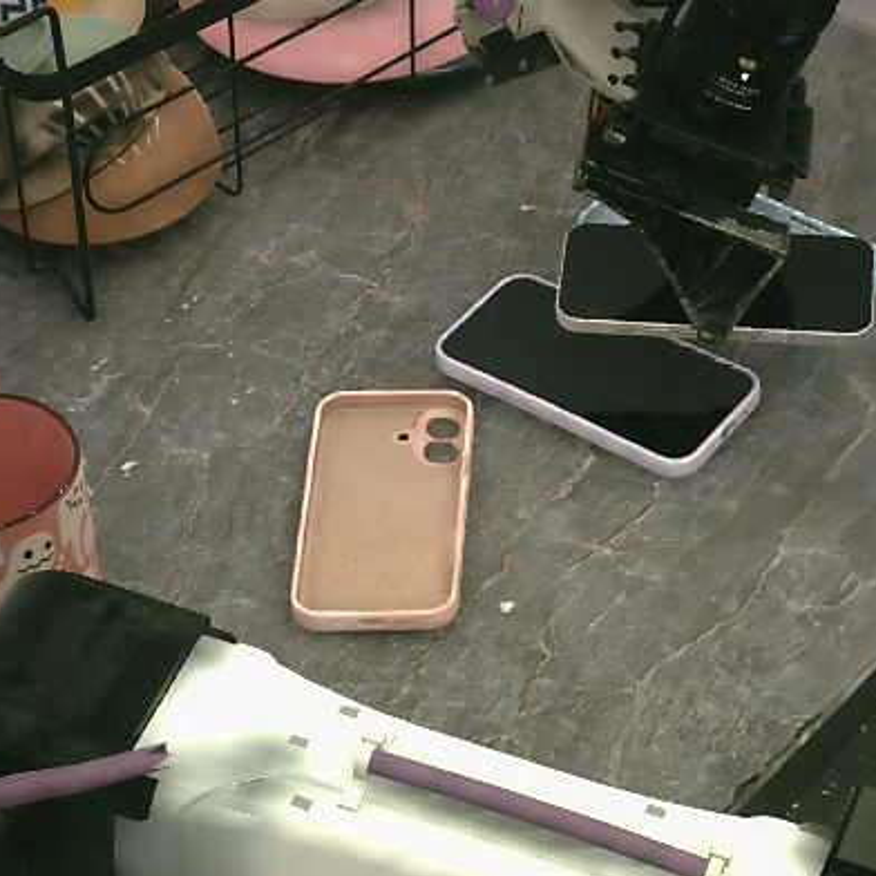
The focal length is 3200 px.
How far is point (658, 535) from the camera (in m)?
1.473
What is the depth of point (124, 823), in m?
0.833
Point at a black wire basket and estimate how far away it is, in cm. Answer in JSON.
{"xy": [135, 48], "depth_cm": 150.3}
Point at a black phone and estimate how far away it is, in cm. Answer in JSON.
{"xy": [521, 325], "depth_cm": 156.5}
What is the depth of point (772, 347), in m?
1.570
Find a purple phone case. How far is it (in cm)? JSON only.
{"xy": [624, 450], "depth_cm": 150.5}
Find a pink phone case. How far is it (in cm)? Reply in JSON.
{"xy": [372, 526], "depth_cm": 147.3}
